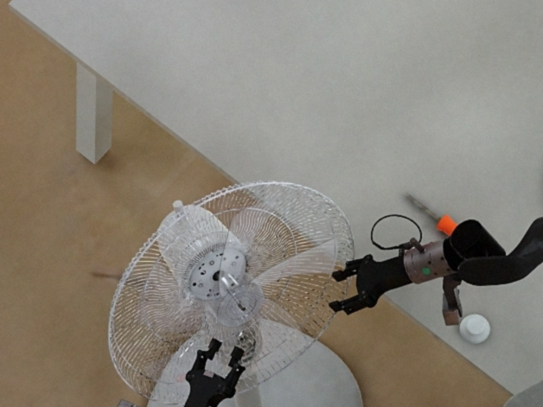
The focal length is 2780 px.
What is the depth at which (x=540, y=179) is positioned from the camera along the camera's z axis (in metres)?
4.743

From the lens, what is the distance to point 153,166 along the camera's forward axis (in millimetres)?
5580

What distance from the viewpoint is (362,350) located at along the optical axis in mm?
5431

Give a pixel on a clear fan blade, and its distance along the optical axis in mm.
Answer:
(213, 311), 4455 mm

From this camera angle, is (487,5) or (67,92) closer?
(487,5)

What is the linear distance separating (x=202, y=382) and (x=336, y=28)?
0.777 m

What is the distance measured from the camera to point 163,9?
4.874 m

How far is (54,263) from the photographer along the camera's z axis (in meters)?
5.506

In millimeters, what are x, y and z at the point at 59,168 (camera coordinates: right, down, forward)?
(-426, -69, 5580)

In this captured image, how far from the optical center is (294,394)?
5337 millimetres

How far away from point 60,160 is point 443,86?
1.067 m

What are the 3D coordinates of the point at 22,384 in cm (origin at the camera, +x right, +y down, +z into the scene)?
(-48.3, 35.3, 541.3)

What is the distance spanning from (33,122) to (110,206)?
0.800ft

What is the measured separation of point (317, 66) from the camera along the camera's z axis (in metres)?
4.828

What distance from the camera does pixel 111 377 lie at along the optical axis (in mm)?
5417

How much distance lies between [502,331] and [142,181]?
1157mm
